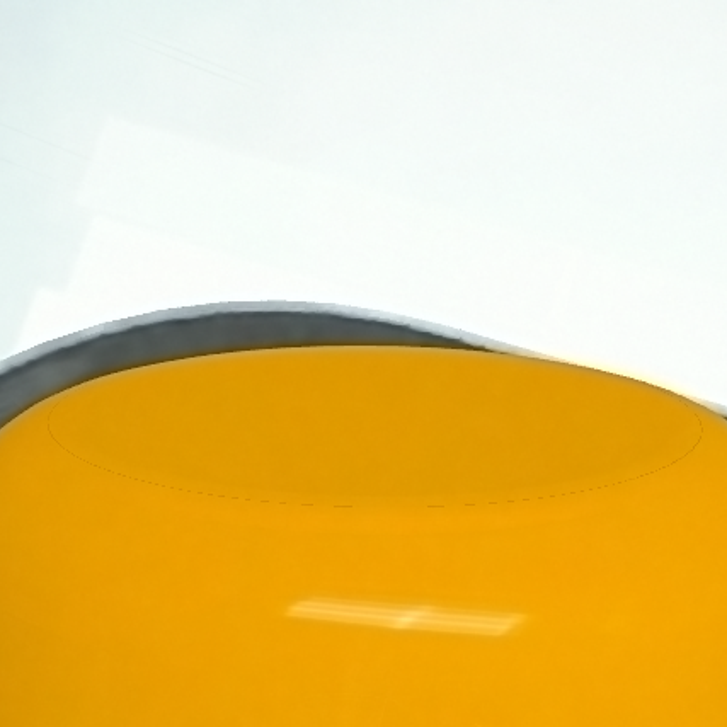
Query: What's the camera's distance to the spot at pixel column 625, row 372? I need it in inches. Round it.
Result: 6
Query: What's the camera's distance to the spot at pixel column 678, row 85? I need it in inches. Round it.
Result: 7
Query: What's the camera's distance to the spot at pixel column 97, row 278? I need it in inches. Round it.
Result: 6
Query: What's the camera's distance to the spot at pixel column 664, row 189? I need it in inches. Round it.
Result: 7
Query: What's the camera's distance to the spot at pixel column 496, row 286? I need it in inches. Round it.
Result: 6
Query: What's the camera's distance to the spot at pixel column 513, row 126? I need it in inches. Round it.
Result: 7
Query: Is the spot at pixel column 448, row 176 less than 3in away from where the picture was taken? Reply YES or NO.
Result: NO.
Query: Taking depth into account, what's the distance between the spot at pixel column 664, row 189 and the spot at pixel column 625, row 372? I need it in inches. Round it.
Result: 1
